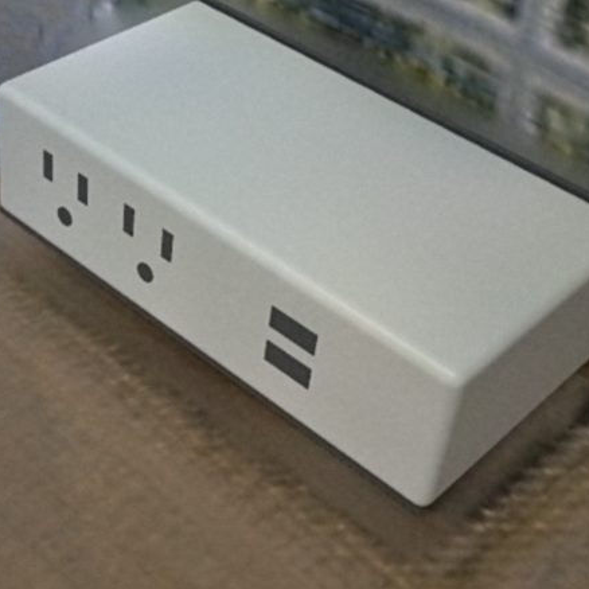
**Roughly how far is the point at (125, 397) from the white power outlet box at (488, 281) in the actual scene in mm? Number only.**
86

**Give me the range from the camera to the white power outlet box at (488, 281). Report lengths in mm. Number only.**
271

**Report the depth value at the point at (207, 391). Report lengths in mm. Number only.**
294

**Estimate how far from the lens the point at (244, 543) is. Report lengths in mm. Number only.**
262

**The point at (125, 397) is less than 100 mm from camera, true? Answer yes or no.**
No.

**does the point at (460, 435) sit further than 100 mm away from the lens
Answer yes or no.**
Yes.

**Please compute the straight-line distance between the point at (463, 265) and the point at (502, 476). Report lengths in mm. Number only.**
49

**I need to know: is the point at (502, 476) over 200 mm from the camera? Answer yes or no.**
Yes.

